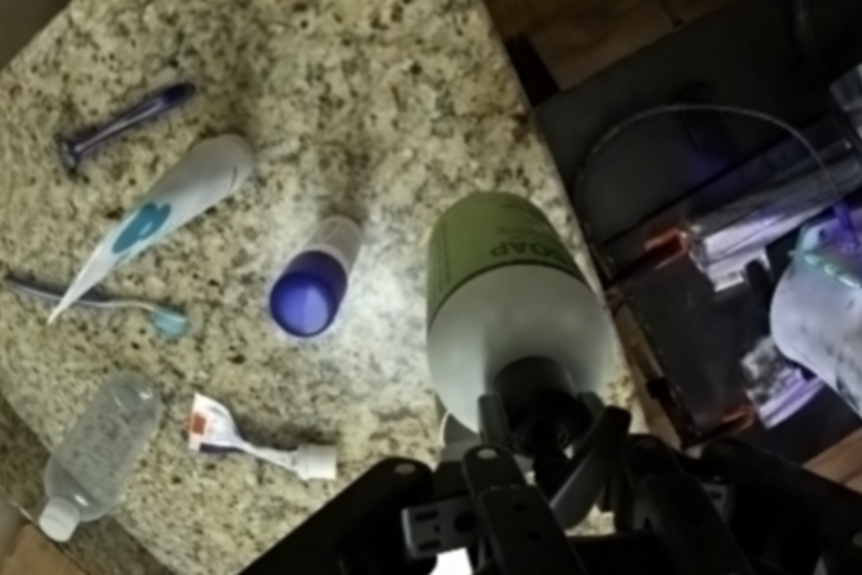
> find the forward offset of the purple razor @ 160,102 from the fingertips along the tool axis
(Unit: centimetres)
Still 18.7 cm.
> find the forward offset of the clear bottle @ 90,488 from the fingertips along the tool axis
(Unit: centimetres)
Still 13.1 cm.
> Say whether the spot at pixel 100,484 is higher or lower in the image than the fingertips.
The spot at pixel 100,484 is lower in the image.
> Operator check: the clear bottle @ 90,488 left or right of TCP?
Left, no doubt.
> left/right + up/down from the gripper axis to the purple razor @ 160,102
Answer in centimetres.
Shift 21.1 cm left and 13.7 cm up.
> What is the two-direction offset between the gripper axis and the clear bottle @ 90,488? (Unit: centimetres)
Go 27.5 cm left and 11.2 cm down.
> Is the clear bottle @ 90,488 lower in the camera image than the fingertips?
Yes.
